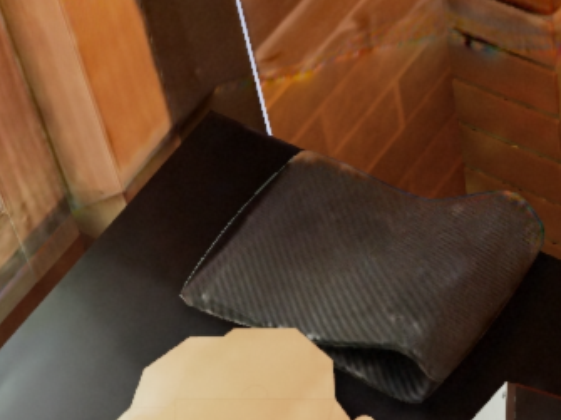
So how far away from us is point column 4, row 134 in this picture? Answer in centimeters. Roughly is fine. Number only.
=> 167
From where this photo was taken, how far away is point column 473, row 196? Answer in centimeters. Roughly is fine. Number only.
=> 158
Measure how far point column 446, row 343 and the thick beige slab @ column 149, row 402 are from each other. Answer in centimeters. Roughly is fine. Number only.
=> 22
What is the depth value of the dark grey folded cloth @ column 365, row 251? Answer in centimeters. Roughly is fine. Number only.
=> 156
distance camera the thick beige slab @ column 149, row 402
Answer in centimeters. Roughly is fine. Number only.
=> 148
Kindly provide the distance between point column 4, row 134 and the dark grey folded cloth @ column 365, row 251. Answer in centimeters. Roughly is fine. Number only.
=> 33
